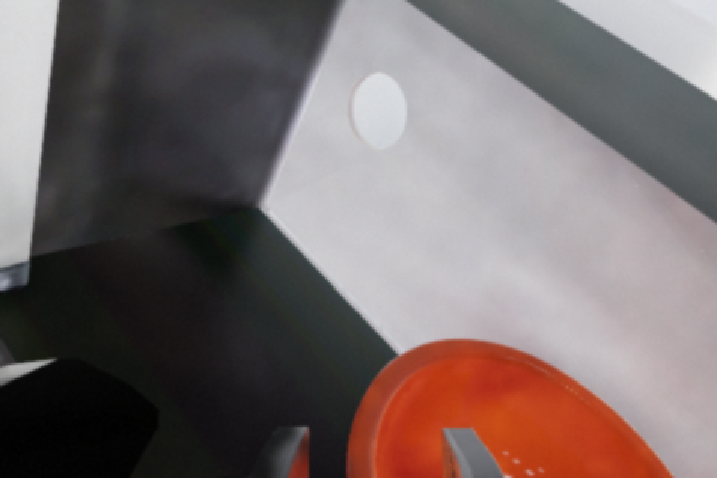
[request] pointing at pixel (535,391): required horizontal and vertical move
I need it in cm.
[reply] Right 5 cm; up 0 cm.
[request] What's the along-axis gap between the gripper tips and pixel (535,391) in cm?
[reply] Roughly 7 cm.
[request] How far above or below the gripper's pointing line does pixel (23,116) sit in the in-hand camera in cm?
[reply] Up 9 cm.
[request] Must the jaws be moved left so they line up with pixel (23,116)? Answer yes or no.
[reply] Yes.
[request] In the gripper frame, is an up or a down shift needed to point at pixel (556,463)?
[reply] Down.
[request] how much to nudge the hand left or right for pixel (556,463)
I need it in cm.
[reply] Right 6 cm.
